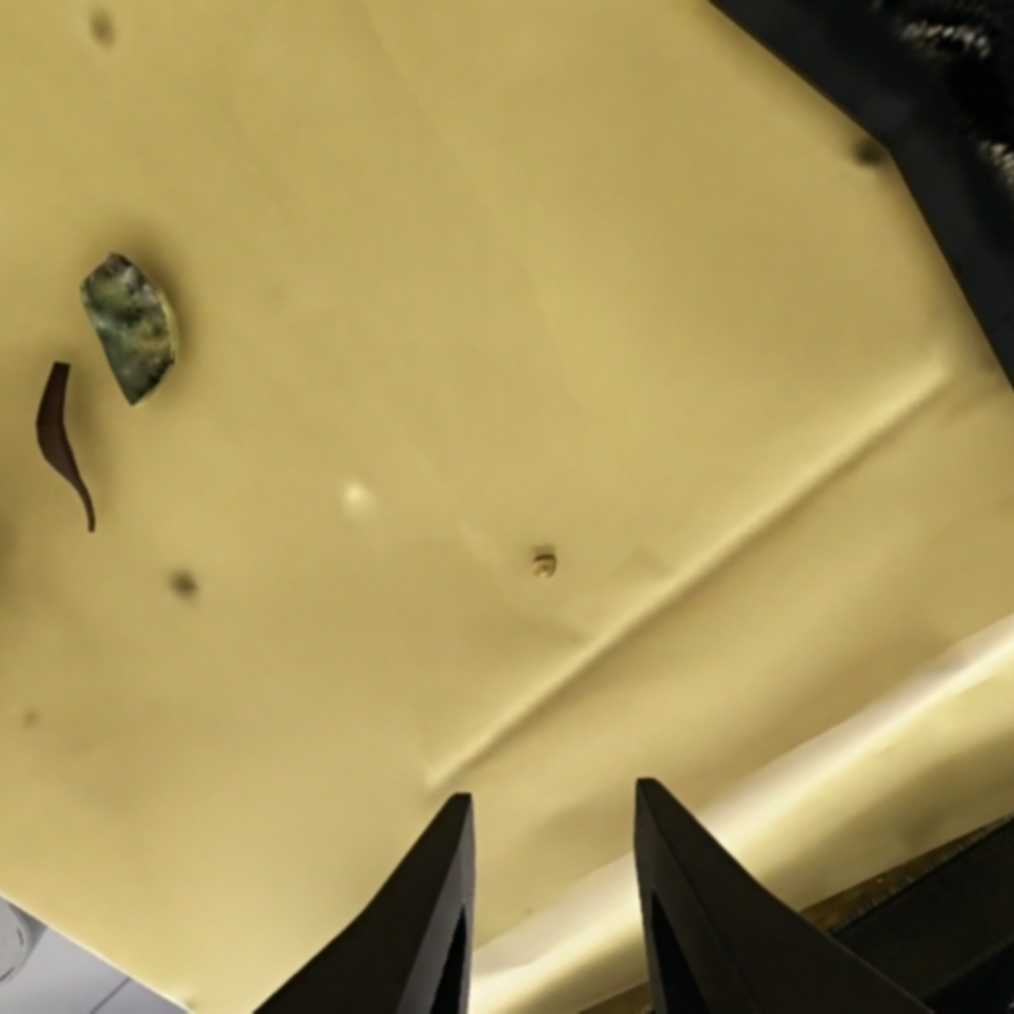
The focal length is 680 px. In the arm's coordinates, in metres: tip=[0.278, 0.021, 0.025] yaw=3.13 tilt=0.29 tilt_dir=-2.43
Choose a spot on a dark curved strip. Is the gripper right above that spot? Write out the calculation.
Dark curved strip: pixel (67, 465)
Going straight down, the gripper lands at: (504, 703)
Offset right in the image ≈ -0.079 m
Offset up in the image ≈ 0.055 m
Image right, in the arm's axes = (cos(yaw), sin(yaw)) = (cos(3.13), sin(3.13)) = (-1.000, 0.012)
Image up, in the arm's axes = (-sin(yaw), cos(yaw)) = (-0.012, -1.000)
Move = offset right * image right + offset up * image up = -0.079 * (-1.000, 0.012) + 0.055 * (-0.012, -1.000) = (0.078, -0.056) m
Target = tip + move = (0.278, 0.021) + (0.078, -0.056) = (0.356, -0.035) m
Distance to move = sqrt(0.078^2 + (-0.056)^2) = 0.096 m
Lined up (within 0.02 m)? 0.096 >= 0.02, so no
